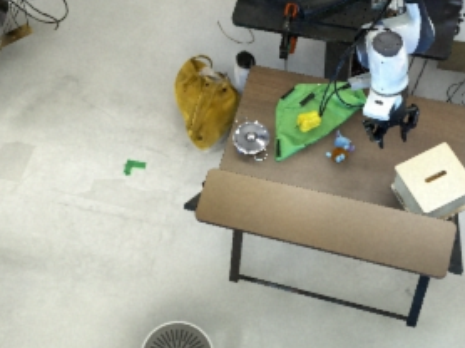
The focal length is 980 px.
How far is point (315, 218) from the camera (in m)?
2.45
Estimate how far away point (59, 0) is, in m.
3.84
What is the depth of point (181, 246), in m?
3.37
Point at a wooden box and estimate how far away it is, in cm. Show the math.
Pixel: (429, 186)
Edge pixels: (401, 202), (464, 170)
Span in the image = √((464 - 401)² + (202 - 170)²) = 71 px
Actual span ≈ 18.1 cm
Distance from the camera = focal length · actual span / span in the image = 980 · 18.1 / 71 = 249.8 cm
